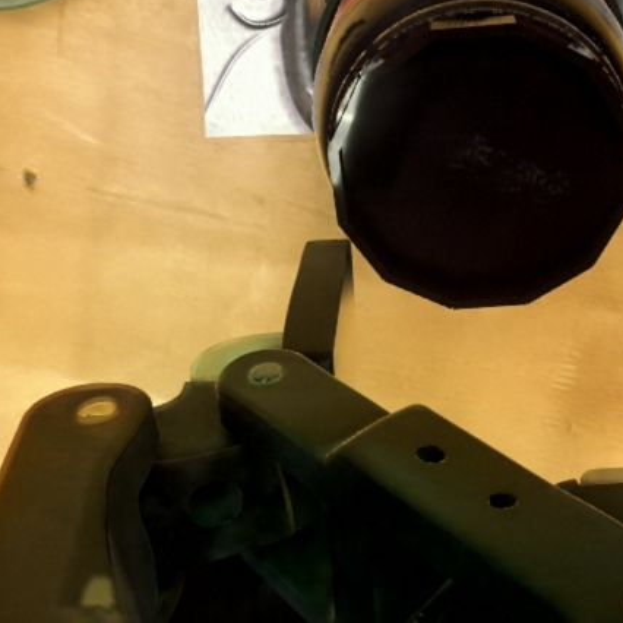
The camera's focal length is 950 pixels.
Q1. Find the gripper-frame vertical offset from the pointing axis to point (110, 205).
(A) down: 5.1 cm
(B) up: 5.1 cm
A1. A

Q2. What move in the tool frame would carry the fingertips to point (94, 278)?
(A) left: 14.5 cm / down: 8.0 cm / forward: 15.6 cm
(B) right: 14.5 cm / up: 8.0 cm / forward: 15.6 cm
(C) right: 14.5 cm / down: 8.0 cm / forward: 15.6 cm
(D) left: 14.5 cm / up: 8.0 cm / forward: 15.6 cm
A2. A

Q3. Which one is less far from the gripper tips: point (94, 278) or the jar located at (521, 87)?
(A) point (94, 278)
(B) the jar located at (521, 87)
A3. B

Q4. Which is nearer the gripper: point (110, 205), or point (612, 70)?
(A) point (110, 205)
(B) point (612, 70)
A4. B

